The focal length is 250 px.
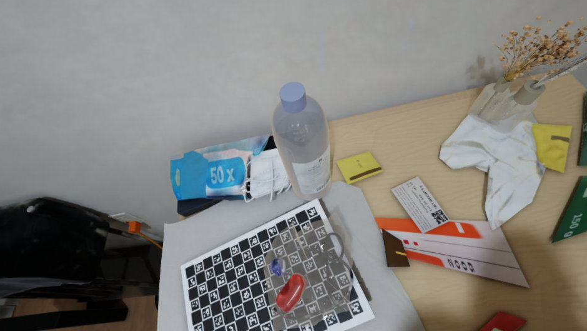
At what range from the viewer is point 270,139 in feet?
1.833

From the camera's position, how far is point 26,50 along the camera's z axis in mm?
347

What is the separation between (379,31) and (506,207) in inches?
14.62

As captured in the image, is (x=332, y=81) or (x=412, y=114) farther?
(x=412, y=114)

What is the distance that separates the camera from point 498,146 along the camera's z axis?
0.486m

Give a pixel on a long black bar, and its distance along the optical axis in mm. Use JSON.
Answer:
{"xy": [95, 317], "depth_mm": 1020}

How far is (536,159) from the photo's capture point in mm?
468

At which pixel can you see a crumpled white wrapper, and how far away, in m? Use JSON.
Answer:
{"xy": [518, 157], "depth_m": 0.471}

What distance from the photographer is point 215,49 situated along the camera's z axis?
0.393 m

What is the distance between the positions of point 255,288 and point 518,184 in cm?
50.1

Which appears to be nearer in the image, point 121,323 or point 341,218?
point 341,218

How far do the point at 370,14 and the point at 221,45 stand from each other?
0.775 feet

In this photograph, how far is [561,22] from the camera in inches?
18.15

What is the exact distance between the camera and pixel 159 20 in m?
0.343

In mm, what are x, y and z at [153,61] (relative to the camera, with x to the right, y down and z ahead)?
(-224, -167, 392)

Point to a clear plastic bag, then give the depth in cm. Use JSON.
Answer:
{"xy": [295, 303], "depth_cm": 36.5}

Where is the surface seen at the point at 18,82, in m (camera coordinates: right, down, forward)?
(-0.439, -0.132, 0.384)

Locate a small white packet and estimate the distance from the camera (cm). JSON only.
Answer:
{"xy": [416, 191], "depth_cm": 47.1}

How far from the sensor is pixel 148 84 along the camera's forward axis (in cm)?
42.7

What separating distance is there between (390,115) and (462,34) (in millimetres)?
186

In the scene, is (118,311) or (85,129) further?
(118,311)
